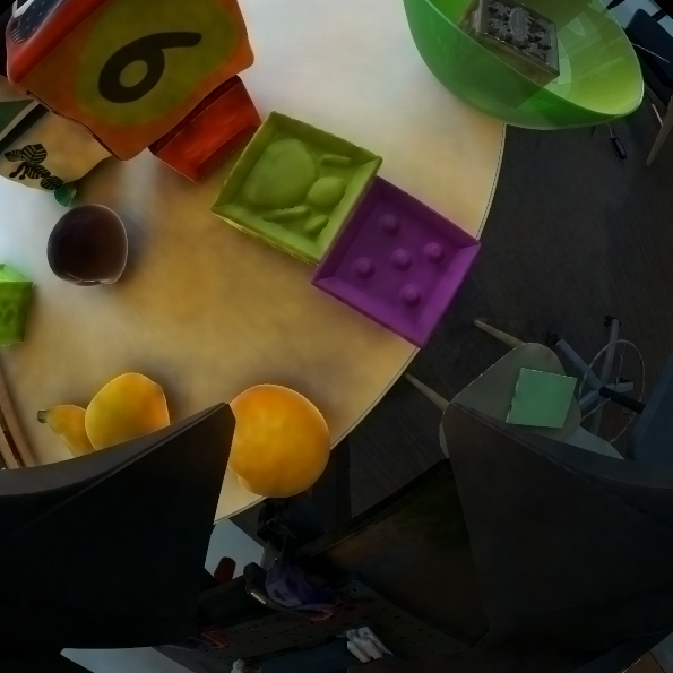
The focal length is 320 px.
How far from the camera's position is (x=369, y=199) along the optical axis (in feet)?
0.41

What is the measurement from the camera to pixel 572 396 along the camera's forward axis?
855 millimetres

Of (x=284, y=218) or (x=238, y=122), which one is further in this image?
(x=238, y=122)

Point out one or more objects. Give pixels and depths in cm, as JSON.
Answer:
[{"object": "numbered cube", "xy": [145, 32], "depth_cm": 5.8}, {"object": "yellow green block", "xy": [325, 175], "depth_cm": 12.7}, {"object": "dark plum", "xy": [79, 252], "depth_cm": 13.2}, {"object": "yellow orange fruit", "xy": [278, 425], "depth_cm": 14.3}, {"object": "purple block", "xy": [398, 242], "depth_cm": 13.1}]

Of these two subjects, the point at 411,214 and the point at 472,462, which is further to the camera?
the point at 411,214

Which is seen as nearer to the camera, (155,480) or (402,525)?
(155,480)

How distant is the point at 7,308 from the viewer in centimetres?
15.9

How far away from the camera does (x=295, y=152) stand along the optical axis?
12.3 centimetres

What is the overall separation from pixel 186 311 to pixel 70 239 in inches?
3.34

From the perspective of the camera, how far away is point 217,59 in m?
0.09

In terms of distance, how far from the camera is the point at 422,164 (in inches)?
6.84

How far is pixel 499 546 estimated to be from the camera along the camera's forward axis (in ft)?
0.20

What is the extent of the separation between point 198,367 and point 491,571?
0.609 ft

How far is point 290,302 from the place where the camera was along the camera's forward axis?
0.608 ft

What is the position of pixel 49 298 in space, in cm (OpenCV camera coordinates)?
(-22.5, -3.2, 18.2)

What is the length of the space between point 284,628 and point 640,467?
38.9 centimetres

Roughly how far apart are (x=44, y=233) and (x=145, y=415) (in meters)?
0.18

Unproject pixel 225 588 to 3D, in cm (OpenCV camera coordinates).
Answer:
(-12.4, 28.1, 27.0)
